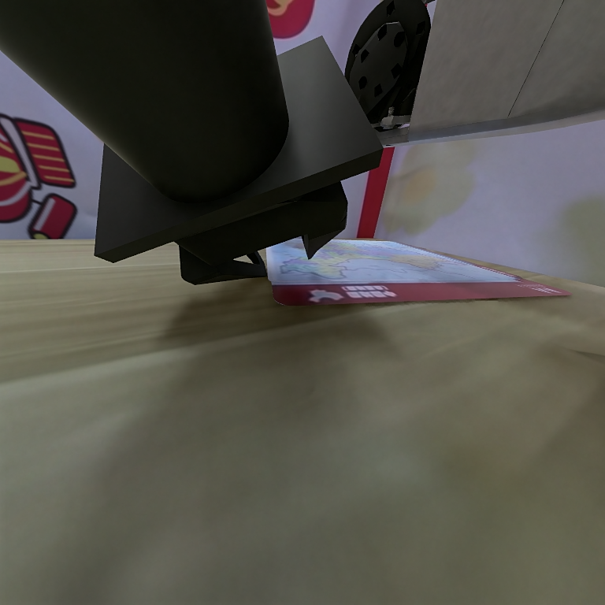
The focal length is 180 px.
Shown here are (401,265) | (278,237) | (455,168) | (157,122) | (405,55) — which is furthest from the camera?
(455,168)

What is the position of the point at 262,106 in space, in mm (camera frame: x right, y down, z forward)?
(-10, -52, 47)

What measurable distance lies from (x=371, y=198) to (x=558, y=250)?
1.057ft

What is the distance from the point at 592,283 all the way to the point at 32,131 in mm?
695

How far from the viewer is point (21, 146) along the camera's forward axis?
8.53 inches

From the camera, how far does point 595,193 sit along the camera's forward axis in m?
0.204

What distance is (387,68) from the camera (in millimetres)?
130

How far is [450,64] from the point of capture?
107 millimetres

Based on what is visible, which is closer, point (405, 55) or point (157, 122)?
point (157, 122)

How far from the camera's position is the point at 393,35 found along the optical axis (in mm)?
121

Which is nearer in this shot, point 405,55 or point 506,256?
point 405,55

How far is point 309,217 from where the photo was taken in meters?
0.075

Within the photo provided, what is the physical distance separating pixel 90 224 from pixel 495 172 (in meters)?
0.621

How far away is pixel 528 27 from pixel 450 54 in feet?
0.109

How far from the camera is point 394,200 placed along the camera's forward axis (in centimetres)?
43.2

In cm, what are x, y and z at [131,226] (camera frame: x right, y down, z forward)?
(-6.0, -2.7, 6.3)

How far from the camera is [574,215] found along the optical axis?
21.8 cm
